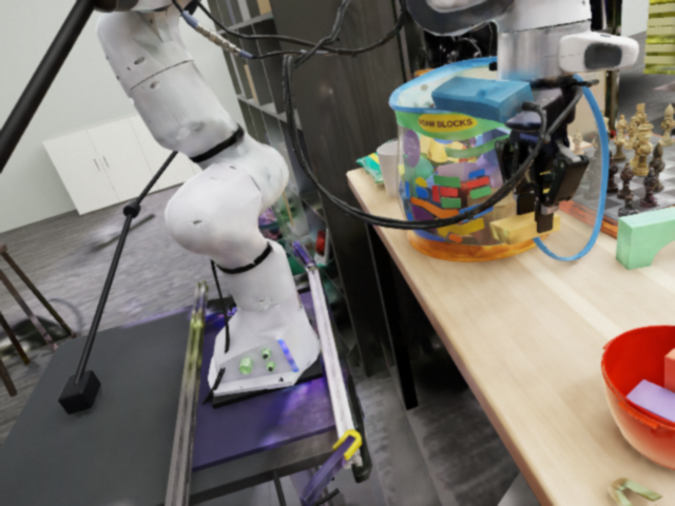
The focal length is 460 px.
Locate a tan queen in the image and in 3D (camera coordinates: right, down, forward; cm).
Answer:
(642, 167), at (60.5, -17.0, 91.8)

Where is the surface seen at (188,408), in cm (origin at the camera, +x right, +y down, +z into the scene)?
(-25.8, 26.9, 80.0)

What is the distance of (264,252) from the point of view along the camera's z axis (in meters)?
0.732

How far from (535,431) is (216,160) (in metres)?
0.571

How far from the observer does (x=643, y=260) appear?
69.9 centimetres

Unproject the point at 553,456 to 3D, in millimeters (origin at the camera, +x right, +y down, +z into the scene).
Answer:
(221, 209, 475)

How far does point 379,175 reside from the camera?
1.229 m

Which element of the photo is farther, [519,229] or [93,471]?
[93,471]

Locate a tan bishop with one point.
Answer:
(671,123)

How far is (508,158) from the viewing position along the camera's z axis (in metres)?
0.594

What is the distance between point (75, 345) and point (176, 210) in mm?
707

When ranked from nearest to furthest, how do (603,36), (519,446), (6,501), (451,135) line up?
(603,36) → (519,446) → (451,135) → (6,501)

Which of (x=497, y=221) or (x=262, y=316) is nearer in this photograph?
(x=497, y=221)

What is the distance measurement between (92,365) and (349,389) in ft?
2.053

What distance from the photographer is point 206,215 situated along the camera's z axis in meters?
0.630

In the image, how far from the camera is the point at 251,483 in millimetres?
706

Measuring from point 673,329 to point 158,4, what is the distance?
27.98 inches

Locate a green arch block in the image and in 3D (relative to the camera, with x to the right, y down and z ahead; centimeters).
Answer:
[636,235], at (43.7, -2.5, 67.8)

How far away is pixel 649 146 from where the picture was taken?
2.939 ft

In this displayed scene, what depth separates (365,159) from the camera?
53.68 inches

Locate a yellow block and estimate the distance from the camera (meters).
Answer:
(525, 222), 0.553 meters
